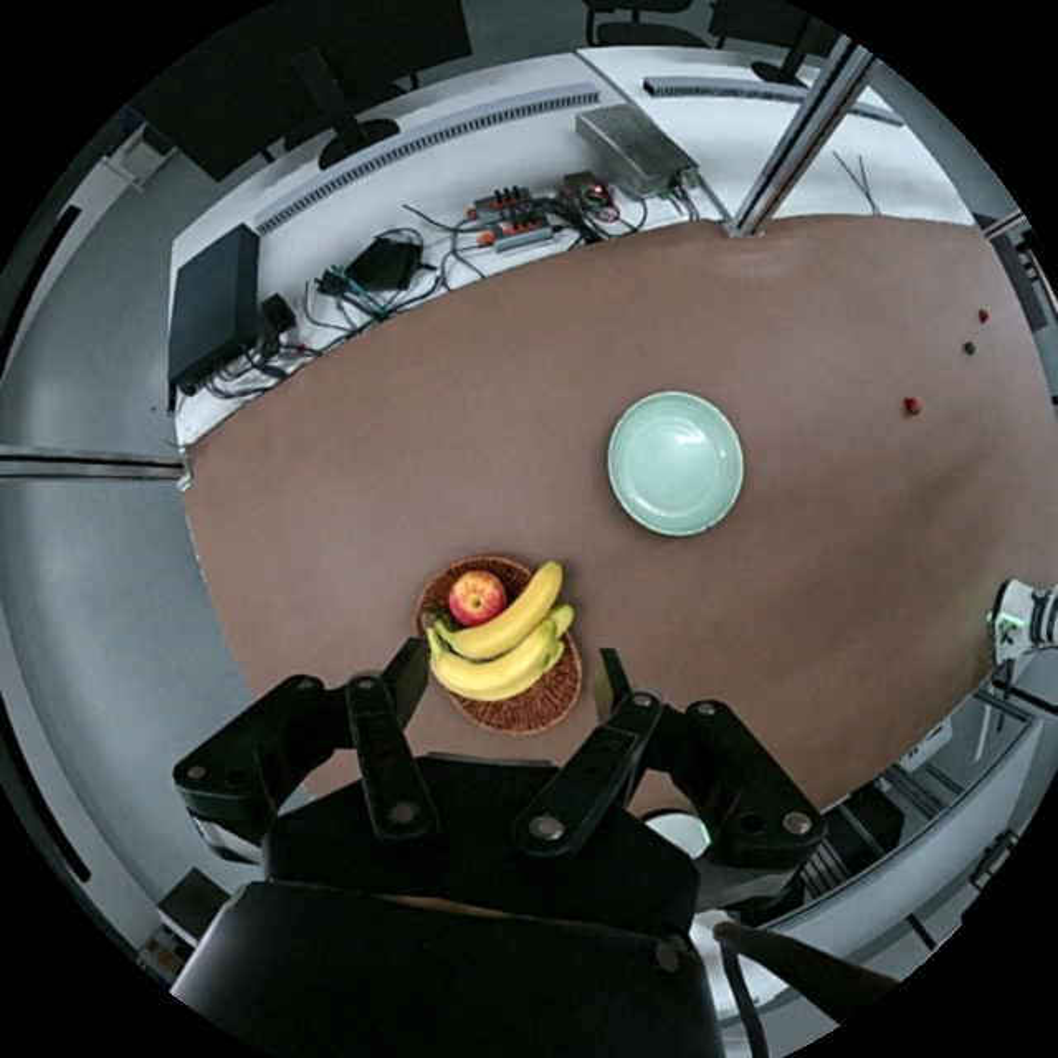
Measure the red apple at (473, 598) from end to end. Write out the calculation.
Physical size: about 7.4 cm
Edges: (451, 610), (502, 585)
Apparent size = sqrt((502 - 451)^2 + (610 - 585)^2) = 57 px
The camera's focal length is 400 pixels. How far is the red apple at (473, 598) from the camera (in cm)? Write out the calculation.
Depth = focal length * physical size / apparent size = 400 * 7.4 / 57 = 51.9 cm
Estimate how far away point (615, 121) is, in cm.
46.9
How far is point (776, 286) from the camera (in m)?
0.52
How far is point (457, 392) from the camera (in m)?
0.56
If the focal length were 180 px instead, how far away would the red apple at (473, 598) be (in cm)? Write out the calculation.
Depth = focal length * physical size / apparent size = 180 * 7.4 / 57 = 23.4 cm
